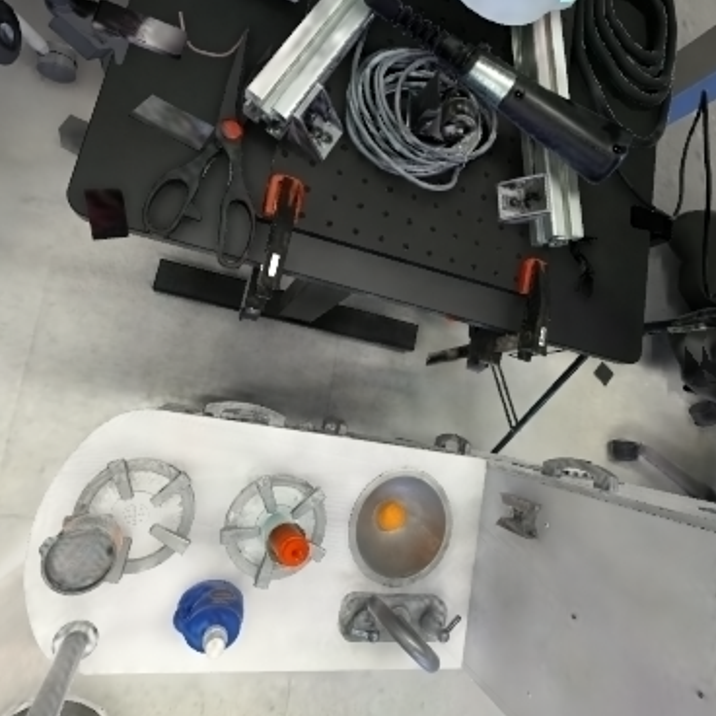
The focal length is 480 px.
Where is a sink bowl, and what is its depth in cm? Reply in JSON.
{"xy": [413, 547], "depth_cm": 74.5}
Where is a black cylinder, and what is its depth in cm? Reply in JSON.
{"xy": [524, 104], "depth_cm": 44.9}
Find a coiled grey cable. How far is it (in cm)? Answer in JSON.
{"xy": [444, 158], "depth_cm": 45.7}
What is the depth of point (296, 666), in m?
0.631
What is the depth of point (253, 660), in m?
0.613
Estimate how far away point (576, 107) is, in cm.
45.0
